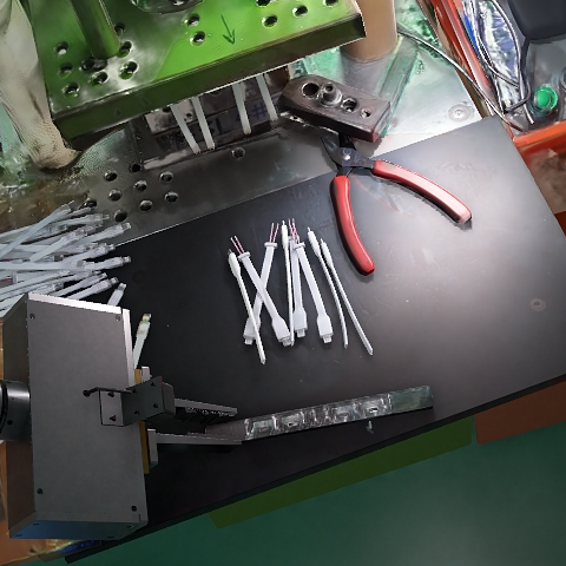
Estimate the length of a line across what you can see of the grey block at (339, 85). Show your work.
Actual span ≈ 9.3 cm
Opposite edges: (303, 75), (398, 103)
Apparent span = sqrt((398 - 303)^2 + (103 - 75)^2) = 99 px
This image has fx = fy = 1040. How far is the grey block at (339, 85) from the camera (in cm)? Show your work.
Distance = focal length * actual span / apparent span = 1040 * 9.3 / 99 = 97.7 cm
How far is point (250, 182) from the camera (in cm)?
95.8
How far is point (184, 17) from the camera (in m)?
0.865
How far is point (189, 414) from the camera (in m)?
0.793
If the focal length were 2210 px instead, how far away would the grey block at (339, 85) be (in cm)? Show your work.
Distance = focal length * actual span / apparent span = 2210 * 9.3 / 99 = 207.6 cm
